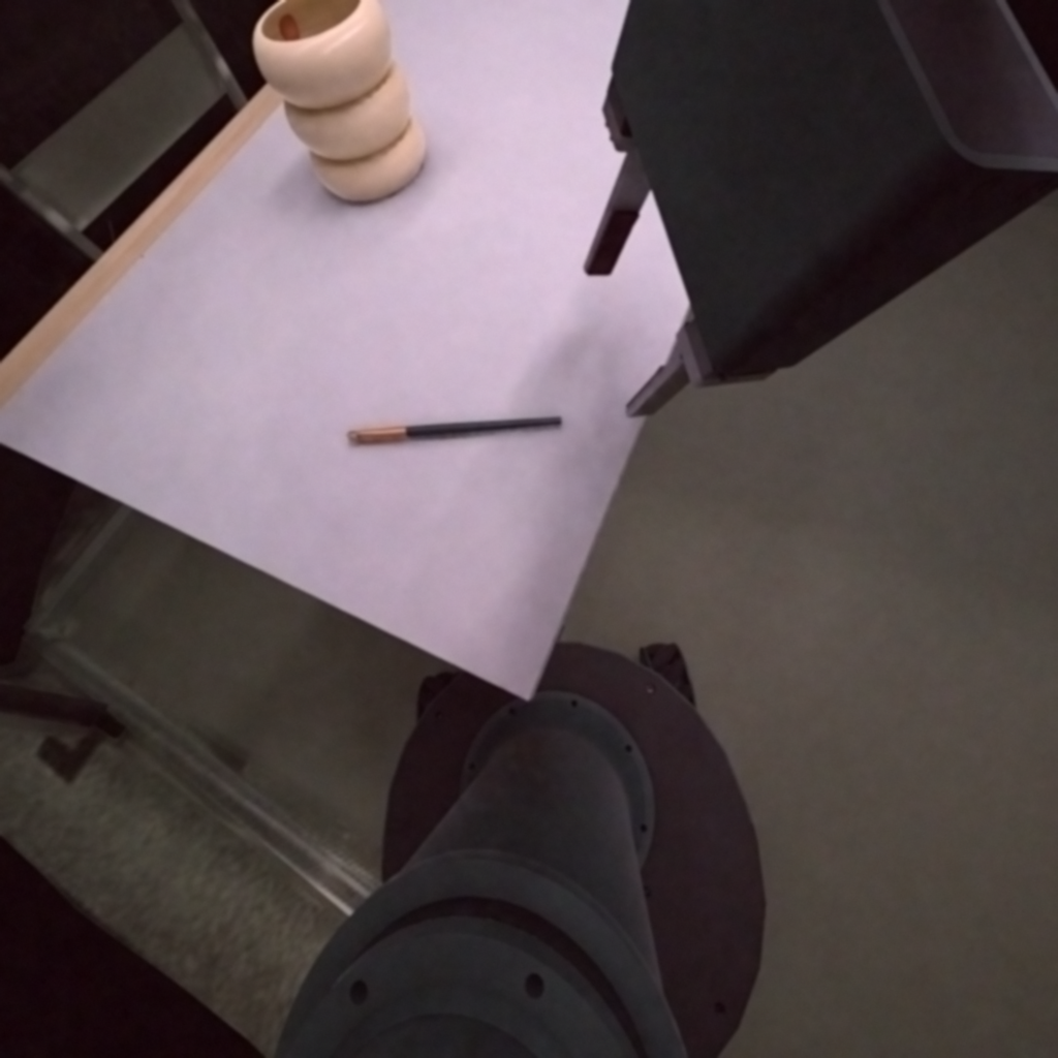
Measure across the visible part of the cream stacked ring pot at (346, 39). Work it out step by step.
True span: about 10.1 cm
Opposite edges: (285, 112), (404, 75)
Apparent span = sqrt((404 - 285)^2 + (112 - 75)^2) = 125 px
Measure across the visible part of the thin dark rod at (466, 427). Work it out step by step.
True span: about 14.5 cm
Opposite edges: (347, 436), (561, 420)
Apparent span = sqrt((561 - 347)^2 + (436 - 420)^2) = 215 px
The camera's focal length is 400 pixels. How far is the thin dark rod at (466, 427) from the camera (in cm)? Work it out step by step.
Distance from the camera = focal length * true span / apparent span = 400 * 14.5 / 215 = 27.0 cm
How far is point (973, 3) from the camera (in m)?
0.09
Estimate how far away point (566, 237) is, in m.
0.32
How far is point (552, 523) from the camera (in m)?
0.24
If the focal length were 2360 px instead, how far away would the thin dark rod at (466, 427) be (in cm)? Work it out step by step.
Distance from the camera = focal length * true span / apparent span = 2360 * 14.5 / 215 = 159.2 cm
